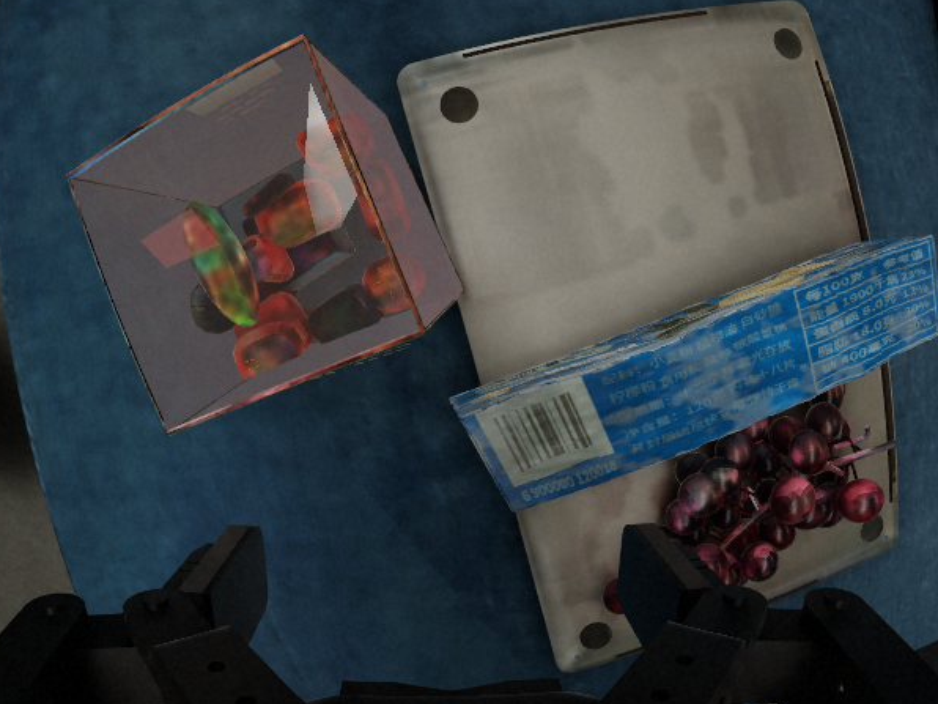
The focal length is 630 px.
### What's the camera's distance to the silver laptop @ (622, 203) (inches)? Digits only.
10.0

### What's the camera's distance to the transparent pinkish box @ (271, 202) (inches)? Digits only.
5.9

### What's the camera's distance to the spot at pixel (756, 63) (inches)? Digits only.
9.7

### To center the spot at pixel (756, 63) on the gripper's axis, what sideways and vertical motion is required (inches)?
5.8 to the right, then 6.7 up

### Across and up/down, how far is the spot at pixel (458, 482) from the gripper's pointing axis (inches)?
0.4 to the right, then 1.0 down

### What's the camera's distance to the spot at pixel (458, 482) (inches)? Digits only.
11.1

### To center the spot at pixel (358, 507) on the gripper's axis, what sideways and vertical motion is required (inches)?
1.5 to the left, then 1.5 down

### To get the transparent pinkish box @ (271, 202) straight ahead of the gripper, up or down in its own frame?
up

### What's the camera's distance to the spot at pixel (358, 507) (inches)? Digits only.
11.1

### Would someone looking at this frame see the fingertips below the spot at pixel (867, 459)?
yes

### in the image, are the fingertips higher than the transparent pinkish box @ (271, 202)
no

